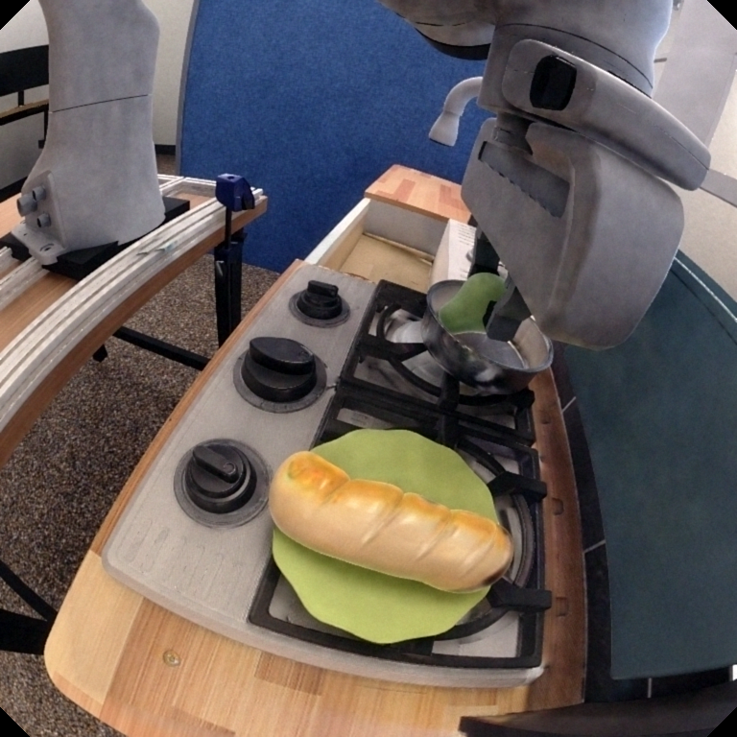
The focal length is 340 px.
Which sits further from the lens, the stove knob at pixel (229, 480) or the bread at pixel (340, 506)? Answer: The stove knob.
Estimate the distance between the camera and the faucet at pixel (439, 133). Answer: Approx. 14.2 inches.
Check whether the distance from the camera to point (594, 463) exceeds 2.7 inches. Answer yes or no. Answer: Yes.
